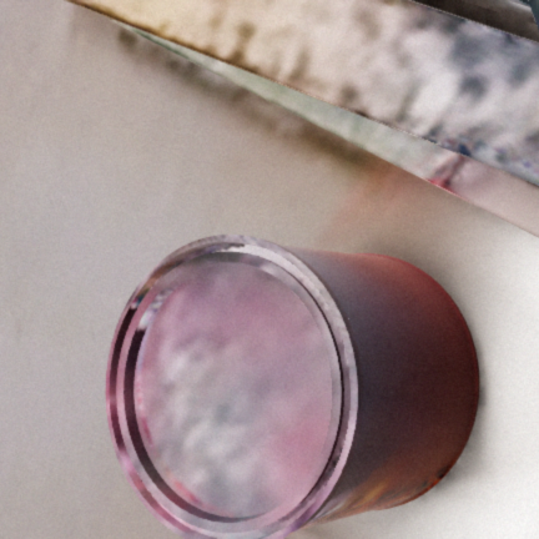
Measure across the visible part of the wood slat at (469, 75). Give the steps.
Actual span ≈ 3.9 cm
Opposite edges: (445, 148), (486, 25)
Span in pixels = √((486 − 445)² + (148 − 25)²) = 130 px
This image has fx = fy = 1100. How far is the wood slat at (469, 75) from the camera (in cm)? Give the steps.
Distance = focal length × actual span ÷ span in pixels = 1100 × 3.9 ÷ 130 = 33.0 cm
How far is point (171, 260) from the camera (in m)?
0.334
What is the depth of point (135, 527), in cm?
44.6
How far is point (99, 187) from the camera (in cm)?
46.4
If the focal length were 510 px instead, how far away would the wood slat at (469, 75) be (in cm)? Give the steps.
Distance = focal length × actual span ÷ span in pixels = 510 × 3.9 ÷ 130 = 15.3 cm
